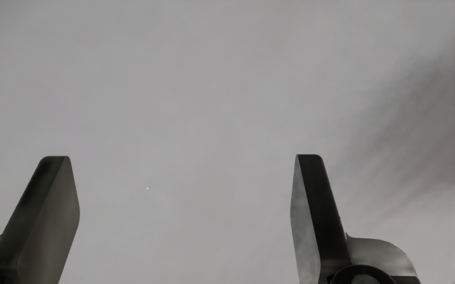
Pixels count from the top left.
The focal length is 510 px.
Is the spot at pixel (13, 62) within a radius of 7 inches around the gripper fingertips?
[a] Yes [b] No
a
fingers to the spot at pixel (227, 4) how far
[a] 3.5 inches [b] 2.4 inches
a
The spot at pixel (424, 133) is on the left or the right of the end effector?
[a] right [b] left
a
For this image, determine the depth of the spot at pixel (424, 133).
[a] 10.9 inches [b] 33.3 inches [c] 19.0 inches [d] 58.3 inches
a
